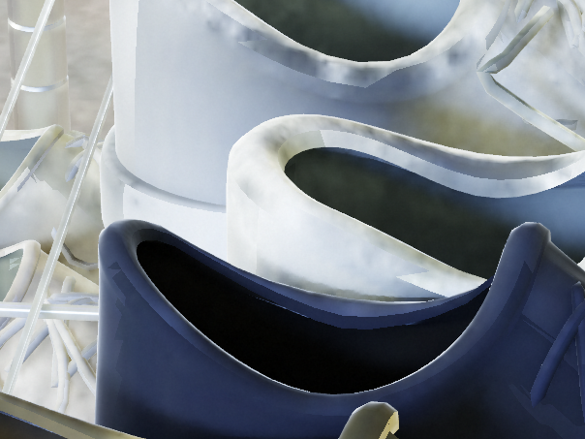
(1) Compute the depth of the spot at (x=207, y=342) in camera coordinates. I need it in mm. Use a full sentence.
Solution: The spot at (x=207, y=342) appears at a camera distance of 909 mm.
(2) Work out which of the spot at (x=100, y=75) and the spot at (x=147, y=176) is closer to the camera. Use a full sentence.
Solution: Comparing the spot at (x=100, y=75) and the spot at (x=147, y=176), the smaller distance from the camera belongs to the spot at (x=147, y=176).
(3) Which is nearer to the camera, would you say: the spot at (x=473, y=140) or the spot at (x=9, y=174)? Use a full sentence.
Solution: Of the two, the spot at (x=473, y=140) and the spot at (x=9, y=174), the one nearest the camera is the spot at (x=473, y=140).
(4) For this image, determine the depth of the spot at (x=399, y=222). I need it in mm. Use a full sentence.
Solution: The spot at (x=399, y=222) has a depth from the camera of 1019 mm.
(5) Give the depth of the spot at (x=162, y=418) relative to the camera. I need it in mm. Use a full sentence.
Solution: The camera sees the spot at (x=162, y=418) at a depth of 916 mm.
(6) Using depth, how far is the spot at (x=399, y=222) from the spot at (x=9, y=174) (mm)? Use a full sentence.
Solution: A string stretched from the spot at (x=399, y=222) to the spot at (x=9, y=174) would measure 391 mm.
